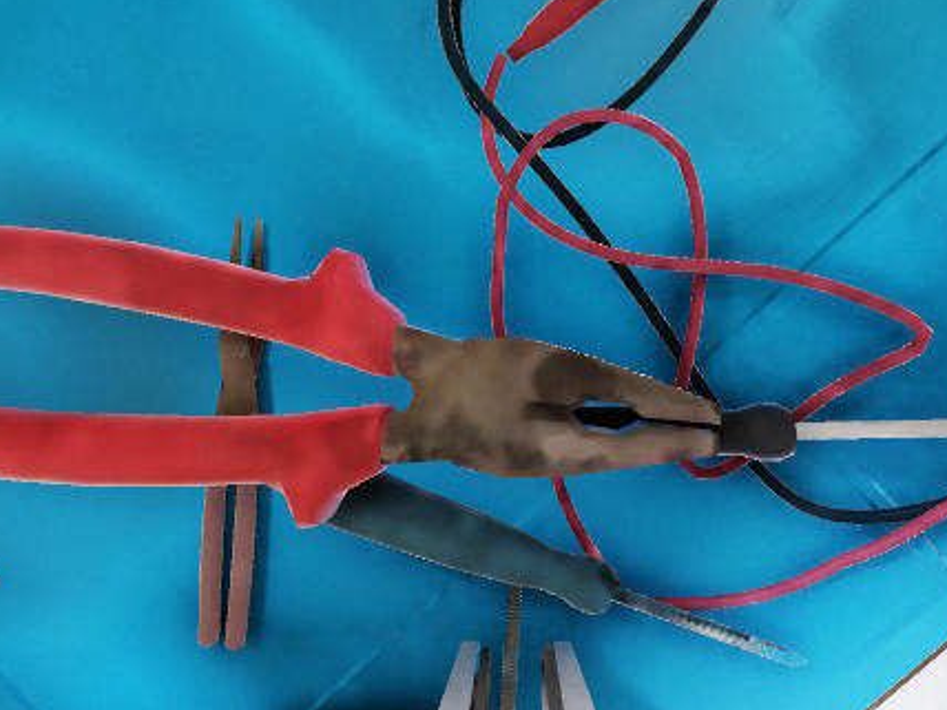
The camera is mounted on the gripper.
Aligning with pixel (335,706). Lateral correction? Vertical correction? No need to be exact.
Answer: 2 inches to the left and 1 inch down.
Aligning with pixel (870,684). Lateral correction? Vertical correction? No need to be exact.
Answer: 3 inches to the right and 0 inches down.
